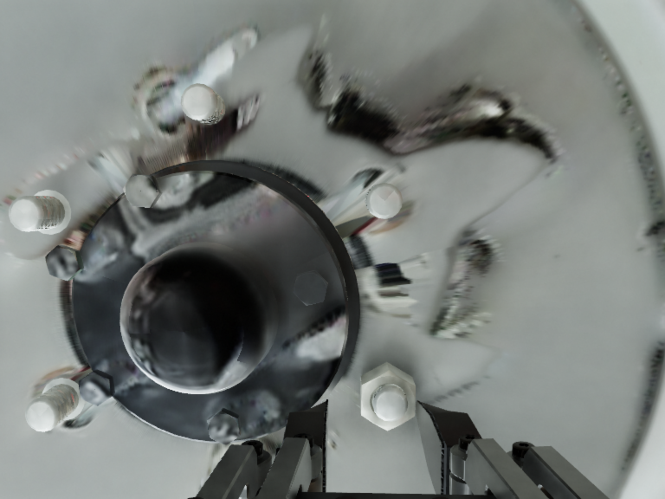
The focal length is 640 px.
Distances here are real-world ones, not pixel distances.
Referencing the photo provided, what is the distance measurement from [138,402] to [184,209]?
0.232 ft

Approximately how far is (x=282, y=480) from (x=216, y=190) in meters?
0.113

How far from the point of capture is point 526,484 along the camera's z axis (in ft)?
0.429

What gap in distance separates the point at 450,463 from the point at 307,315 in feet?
0.249

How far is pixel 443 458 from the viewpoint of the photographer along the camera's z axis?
0.175 metres

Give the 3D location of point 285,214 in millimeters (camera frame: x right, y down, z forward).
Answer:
(-16, -12, 218)

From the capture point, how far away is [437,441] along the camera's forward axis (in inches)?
7.15

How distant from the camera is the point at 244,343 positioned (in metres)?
0.190

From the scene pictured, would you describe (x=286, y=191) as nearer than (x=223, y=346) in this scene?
No

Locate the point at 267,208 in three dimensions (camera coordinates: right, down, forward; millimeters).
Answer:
(-22, -14, 218)

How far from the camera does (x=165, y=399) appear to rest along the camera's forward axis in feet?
0.745

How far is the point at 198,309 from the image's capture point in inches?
7.33

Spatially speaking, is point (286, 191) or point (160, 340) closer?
point (160, 340)

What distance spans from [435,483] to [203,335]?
3.14 inches

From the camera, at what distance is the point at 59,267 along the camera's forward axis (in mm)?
217

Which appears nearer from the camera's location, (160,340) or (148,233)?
(160,340)

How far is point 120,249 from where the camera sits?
22.1 centimetres
